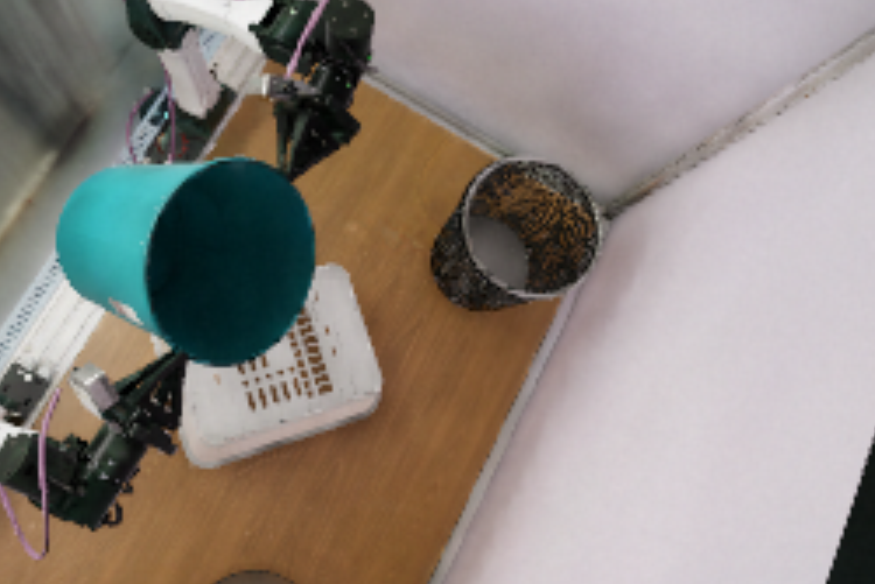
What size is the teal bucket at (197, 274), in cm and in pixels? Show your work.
True span ≈ 32.0 cm
Edges: (60, 262), (314, 262)
Apparent span = 314 - 60 = 254 px
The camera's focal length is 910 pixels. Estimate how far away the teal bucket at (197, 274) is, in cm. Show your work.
Distance = focal length · true span / apparent span = 910 · 32.0 / 254 = 114.6 cm
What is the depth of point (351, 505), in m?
1.550
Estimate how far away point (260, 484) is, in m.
1.528
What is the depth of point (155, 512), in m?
1.485
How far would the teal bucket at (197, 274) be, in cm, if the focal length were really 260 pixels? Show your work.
Distance = focal length · true span / apparent span = 260 · 32.0 / 254 = 32.8 cm
